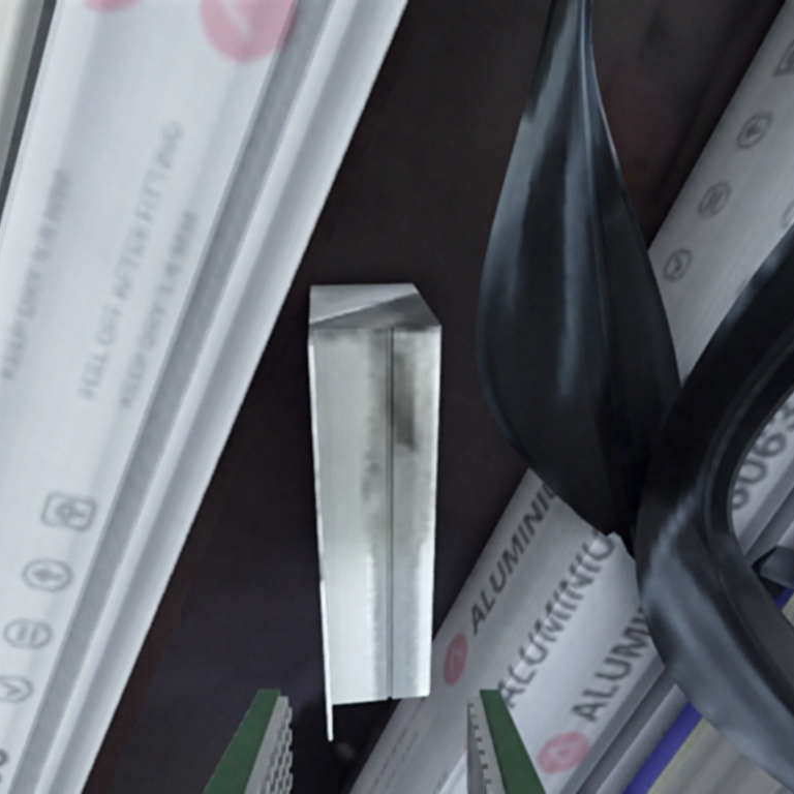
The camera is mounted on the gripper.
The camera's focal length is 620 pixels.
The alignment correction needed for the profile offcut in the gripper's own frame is 0.6cm to the left and 5.4cm up.
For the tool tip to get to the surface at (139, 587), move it 6.0cm to the left, 3.1cm up and 1.4cm forward.
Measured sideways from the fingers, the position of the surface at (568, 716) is 5.6cm to the right.
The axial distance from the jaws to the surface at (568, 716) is 4.6cm.
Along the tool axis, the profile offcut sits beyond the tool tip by 1.8cm.
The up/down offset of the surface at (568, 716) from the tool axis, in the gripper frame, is 2.1cm down.
